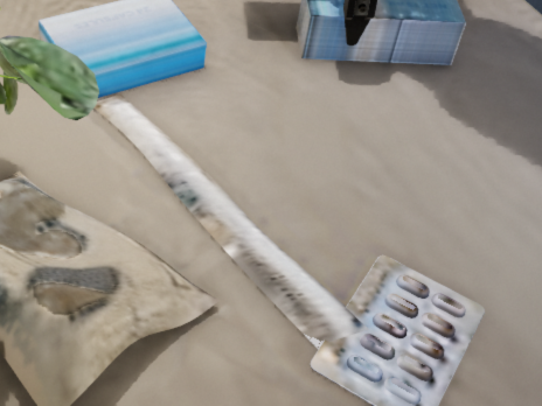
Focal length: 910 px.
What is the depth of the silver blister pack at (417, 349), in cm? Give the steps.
Actual span ~ 6.0 cm
Endpoints: (356, 318), (455, 369)
Span in the image = sqrt((455 - 356)**2 + (369 - 318)**2) = 111 px
Depth = focal length * actual span / span in the image = 910 * 6.0 / 111 = 49.2 cm
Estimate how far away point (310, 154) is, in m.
0.617
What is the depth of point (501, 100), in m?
0.677
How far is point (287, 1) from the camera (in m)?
0.746
